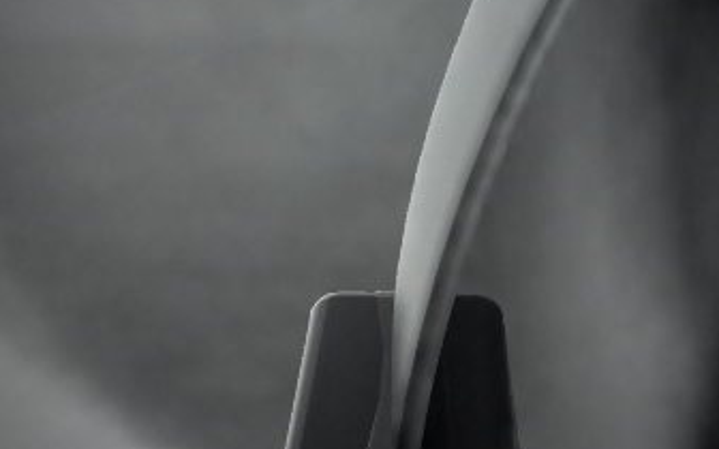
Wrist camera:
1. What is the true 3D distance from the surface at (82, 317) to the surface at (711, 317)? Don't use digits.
three inches
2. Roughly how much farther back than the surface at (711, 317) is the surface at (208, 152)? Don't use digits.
two inches
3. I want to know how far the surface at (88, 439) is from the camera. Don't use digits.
nine inches
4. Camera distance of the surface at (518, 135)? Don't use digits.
six inches
